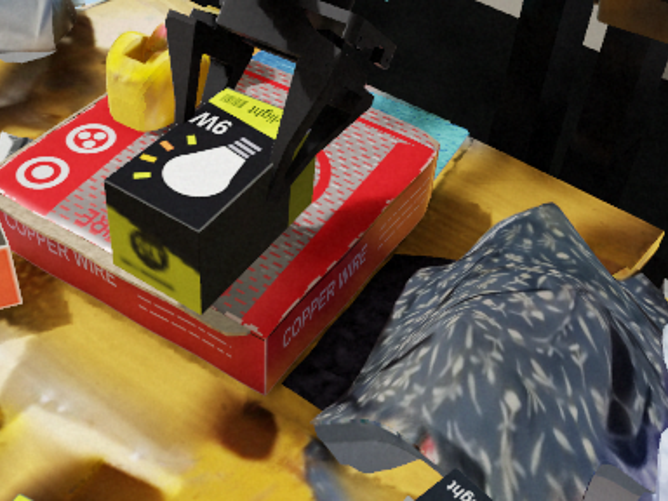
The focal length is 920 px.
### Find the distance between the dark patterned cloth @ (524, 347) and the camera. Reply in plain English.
I'd estimate 0.477 metres.

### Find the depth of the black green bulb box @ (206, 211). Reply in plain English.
Roughly 0.430 metres.

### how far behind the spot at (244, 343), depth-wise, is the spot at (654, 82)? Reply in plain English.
My estimate is 0.441 metres.

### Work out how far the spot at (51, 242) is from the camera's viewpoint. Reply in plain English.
Approximately 0.567 metres.

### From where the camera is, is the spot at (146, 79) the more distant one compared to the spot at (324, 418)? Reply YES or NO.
YES

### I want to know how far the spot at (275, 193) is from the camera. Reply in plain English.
Close to 0.475 metres.

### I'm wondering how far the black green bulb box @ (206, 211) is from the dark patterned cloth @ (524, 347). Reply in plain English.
Around 0.180 metres.

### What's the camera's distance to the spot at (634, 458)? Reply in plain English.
Its depth is about 0.477 metres.

